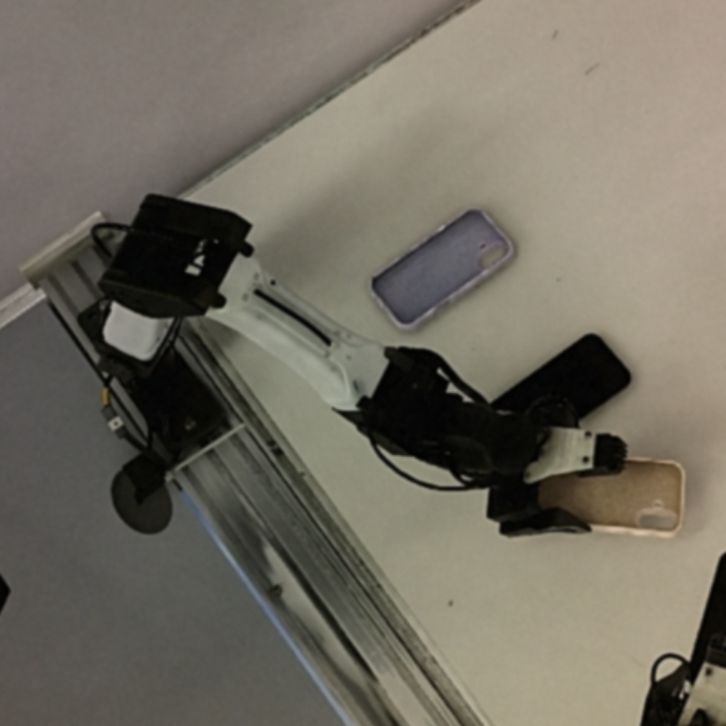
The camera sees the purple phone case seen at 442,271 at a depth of 7 feet.
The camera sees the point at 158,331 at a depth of 6 feet.
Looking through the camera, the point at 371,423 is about 6 feet away.
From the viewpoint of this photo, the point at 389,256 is 7 feet away.
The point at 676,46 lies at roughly 7 feet from the camera.
